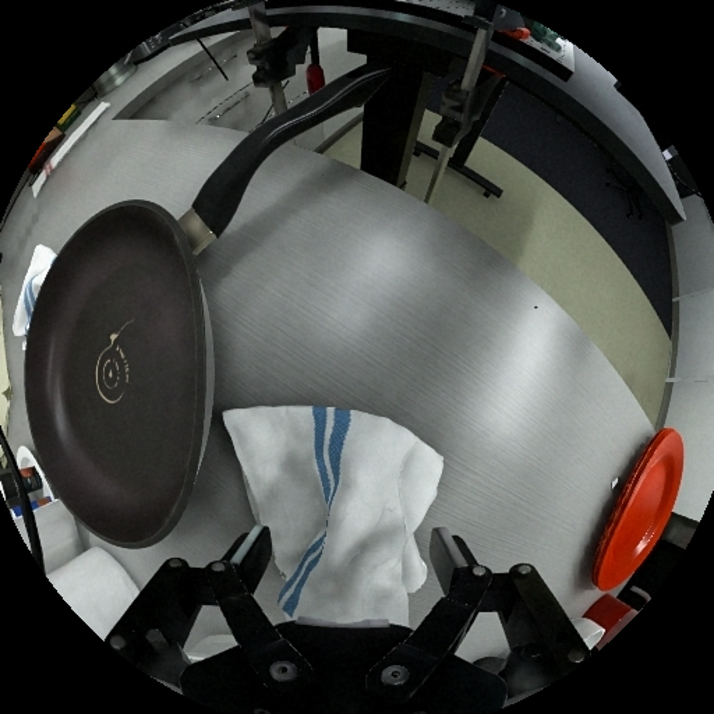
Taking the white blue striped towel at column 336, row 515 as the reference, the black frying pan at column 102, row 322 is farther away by 2.9 inches.
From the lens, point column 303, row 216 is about 7.8 inches away.
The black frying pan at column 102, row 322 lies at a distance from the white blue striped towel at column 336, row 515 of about 11.5 inches.
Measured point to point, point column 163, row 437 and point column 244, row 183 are 8.3 inches apart.
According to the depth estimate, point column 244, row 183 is 5.5 inches from the camera.
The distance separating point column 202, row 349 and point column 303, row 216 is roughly 5.5 inches.
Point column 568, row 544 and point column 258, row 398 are 14.8 inches apart.
